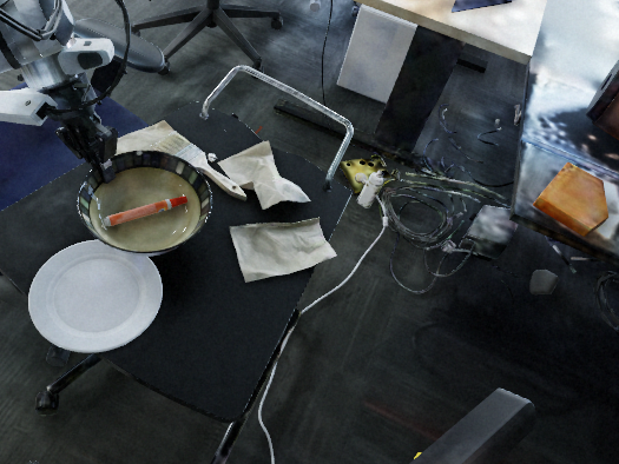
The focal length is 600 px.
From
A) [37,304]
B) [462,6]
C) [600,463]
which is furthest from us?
[600,463]

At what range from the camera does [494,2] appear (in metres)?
1.635

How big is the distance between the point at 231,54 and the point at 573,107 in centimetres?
136.1

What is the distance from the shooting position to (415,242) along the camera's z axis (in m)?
2.038

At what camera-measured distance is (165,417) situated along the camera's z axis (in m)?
1.530

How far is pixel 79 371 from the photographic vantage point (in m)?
1.449

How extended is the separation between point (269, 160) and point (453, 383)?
3.186ft

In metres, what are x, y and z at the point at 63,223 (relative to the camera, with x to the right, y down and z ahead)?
(-0.403, -0.016, 0.961)

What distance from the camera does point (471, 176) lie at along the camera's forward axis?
7.376 ft

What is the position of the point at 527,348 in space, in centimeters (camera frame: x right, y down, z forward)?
(65.5, 34.4, 188.2)

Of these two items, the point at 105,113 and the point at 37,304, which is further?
the point at 105,113

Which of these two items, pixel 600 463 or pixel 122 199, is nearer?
pixel 122 199

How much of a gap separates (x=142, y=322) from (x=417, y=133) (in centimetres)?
152.4

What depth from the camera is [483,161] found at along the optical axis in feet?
7.717

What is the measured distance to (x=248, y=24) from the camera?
2589mm

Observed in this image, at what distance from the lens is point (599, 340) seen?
1955 millimetres

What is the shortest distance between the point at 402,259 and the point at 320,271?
28.9 centimetres

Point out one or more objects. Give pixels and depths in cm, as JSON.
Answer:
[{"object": "white plate", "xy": [127, 289], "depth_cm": 91.4}, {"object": "off-white cloth", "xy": [265, 246], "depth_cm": 101.3}]
